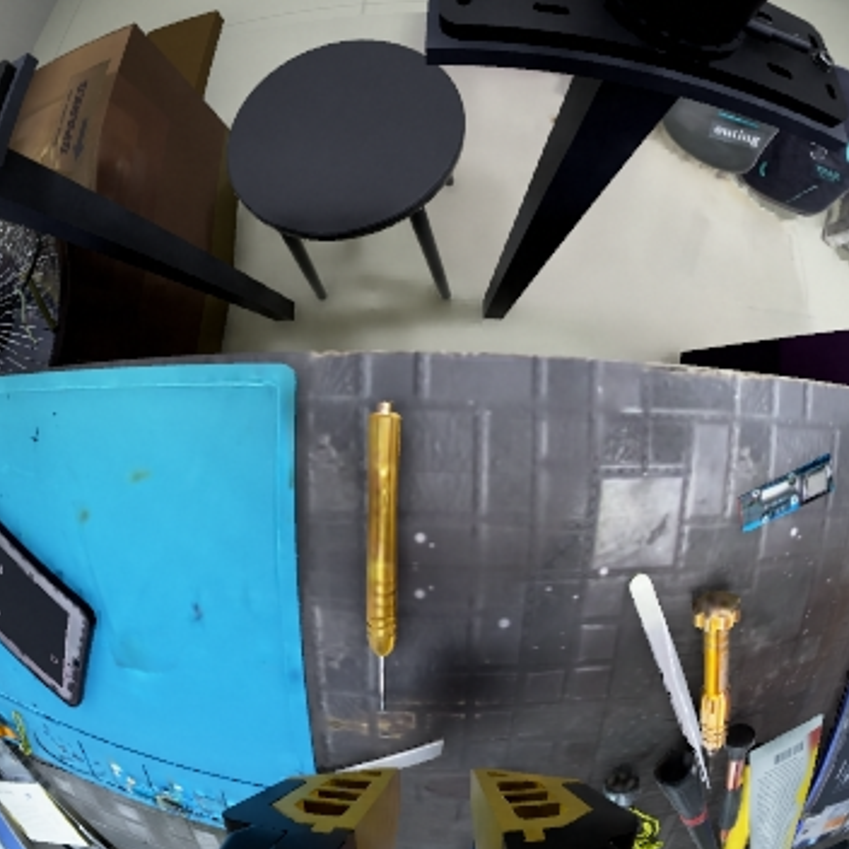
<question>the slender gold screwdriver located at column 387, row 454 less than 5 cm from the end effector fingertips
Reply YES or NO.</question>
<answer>NO.</answer>
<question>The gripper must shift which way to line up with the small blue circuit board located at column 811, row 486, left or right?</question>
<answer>right</answer>
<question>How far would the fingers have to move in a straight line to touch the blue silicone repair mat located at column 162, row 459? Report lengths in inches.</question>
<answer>5.8</answer>
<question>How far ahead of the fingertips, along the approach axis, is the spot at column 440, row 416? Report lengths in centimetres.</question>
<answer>2.9</answer>
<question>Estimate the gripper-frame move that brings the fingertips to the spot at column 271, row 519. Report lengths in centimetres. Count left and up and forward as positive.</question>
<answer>[+5.9, +8.0, +3.4]</answer>
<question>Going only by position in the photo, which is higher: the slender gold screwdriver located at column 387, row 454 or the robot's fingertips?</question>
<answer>The slender gold screwdriver located at column 387, row 454.</answer>
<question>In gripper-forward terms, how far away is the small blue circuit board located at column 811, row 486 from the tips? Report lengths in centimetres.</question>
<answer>2.8</answer>
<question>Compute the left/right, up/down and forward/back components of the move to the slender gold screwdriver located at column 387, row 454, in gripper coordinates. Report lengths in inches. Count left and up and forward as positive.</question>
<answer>[+0.6, +4.0, +0.8]</answer>
